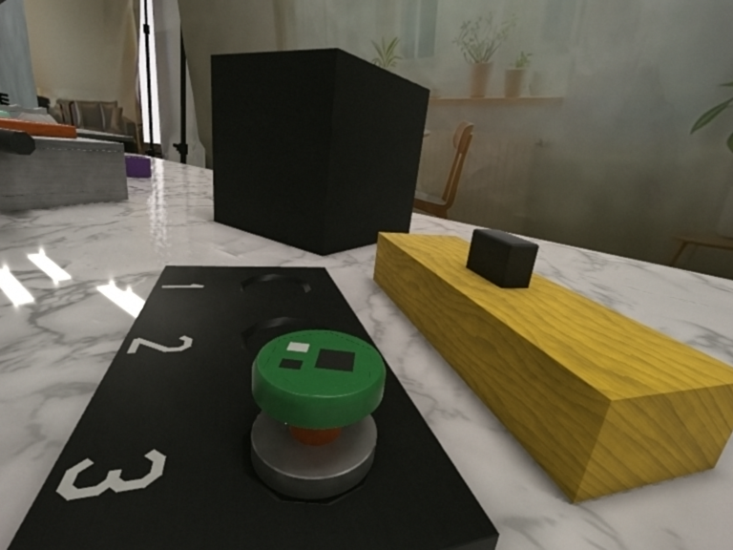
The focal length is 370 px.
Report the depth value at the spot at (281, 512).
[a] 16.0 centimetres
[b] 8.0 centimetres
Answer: b
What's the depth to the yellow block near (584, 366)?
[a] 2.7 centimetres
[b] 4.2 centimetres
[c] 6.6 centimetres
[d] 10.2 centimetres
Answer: d
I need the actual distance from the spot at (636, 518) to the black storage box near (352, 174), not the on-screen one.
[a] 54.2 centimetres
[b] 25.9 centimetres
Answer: b
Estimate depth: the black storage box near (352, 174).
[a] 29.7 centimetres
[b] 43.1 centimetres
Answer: a
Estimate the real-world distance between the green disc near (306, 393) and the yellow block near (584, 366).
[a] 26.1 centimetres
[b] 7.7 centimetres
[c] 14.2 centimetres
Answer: b
